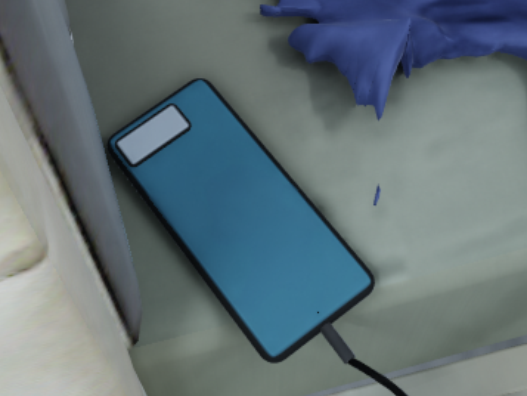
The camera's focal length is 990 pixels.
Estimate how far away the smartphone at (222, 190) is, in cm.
54.9
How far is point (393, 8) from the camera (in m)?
0.558
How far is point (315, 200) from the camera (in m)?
0.528
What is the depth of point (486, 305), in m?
0.567
